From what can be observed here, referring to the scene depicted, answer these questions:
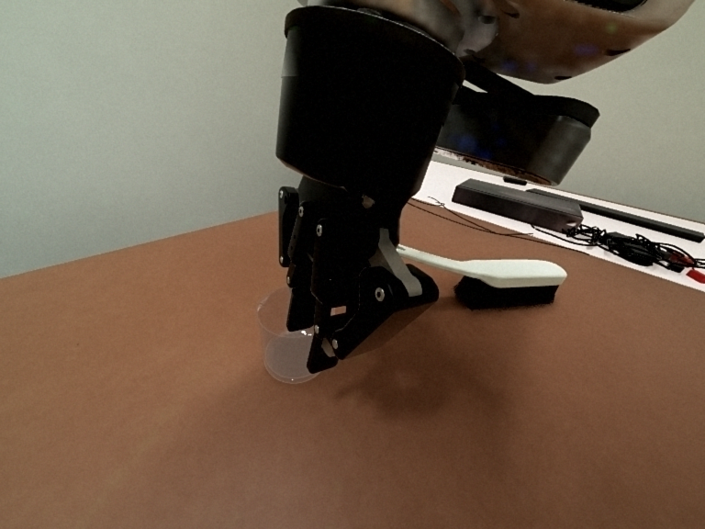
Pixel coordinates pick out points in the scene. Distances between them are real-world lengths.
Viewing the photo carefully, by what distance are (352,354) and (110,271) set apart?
0.34m

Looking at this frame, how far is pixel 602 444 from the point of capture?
0.20 metres

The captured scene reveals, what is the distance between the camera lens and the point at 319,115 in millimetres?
89

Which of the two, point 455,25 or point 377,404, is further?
point 377,404

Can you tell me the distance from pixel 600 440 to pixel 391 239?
0.829 ft

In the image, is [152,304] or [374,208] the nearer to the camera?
[374,208]

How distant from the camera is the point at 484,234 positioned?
54.3 cm

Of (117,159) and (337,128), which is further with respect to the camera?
(117,159)

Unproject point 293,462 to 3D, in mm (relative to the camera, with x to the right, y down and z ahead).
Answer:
(-39, 131, 166)

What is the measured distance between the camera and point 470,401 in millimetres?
216

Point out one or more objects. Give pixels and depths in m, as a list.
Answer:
- white brush (495,278): 0.296 m
- dark rectangular box (512,202): 0.645 m
- black bar (672,230): 0.704 m

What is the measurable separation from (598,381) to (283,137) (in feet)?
1.16

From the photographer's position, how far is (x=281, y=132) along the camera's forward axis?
0.10 meters

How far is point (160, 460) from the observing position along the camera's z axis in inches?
6.25

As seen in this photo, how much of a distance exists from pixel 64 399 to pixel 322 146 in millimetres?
258

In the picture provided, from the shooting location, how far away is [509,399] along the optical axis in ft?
0.73

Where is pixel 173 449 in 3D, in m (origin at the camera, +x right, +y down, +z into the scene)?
(-0.118, 0.121, 0.164)

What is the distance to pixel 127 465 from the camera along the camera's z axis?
6.10 inches
